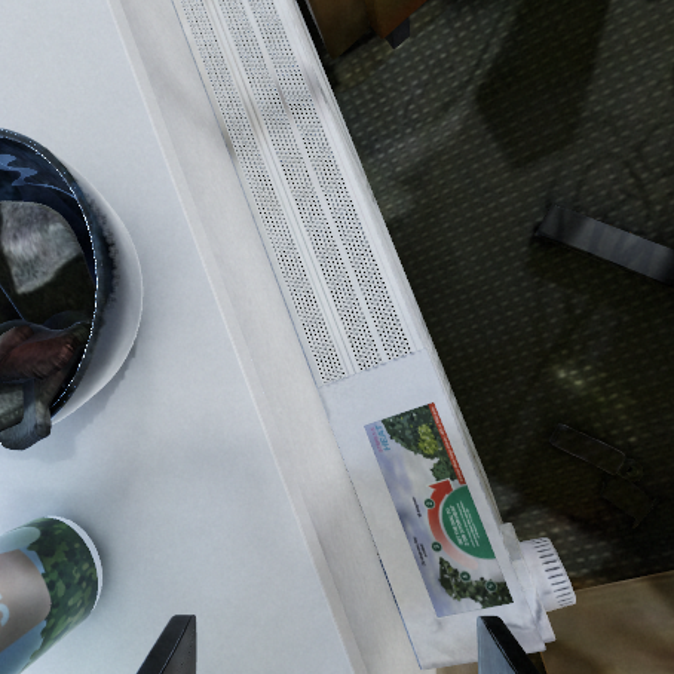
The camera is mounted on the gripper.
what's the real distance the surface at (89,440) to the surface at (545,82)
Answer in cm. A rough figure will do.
About 112 centimeters.
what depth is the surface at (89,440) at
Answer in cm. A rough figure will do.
About 30 centimeters.
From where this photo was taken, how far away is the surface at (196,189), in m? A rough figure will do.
About 0.34 meters.
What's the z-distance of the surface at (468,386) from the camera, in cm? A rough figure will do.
About 98 centimeters.
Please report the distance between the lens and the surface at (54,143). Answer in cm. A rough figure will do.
About 30 centimeters.
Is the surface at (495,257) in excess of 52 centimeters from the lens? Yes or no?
Yes.
